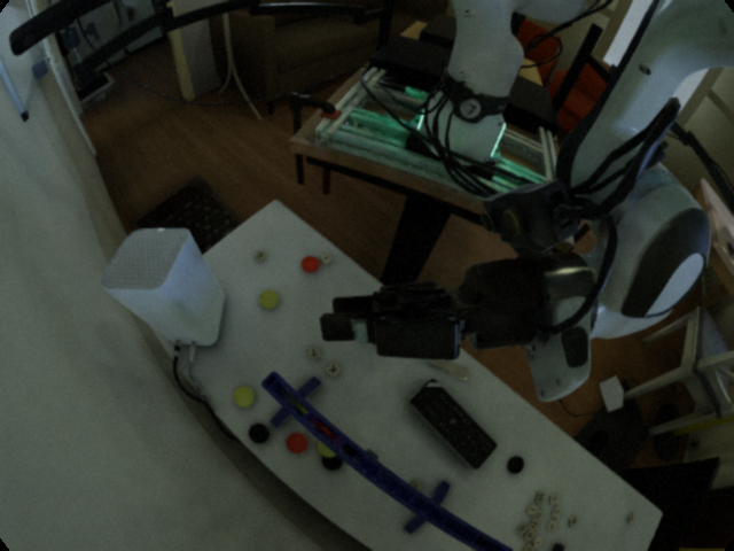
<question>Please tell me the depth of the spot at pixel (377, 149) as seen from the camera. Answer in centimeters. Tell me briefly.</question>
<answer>Maybe 53.2 cm.</answer>
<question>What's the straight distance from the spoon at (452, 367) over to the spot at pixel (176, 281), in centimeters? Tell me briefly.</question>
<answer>Approximately 43.0 cm.</answer>
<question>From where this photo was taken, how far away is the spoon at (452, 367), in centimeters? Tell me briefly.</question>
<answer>About 49.1 cm from the camera.</answer>
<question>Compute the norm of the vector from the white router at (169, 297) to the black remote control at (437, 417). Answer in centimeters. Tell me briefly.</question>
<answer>About 39.9 cm.</answer>
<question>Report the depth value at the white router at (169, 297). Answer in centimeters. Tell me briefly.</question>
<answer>It's 30.0 cm away.</answer>
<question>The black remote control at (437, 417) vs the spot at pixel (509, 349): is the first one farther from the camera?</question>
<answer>no</answer>
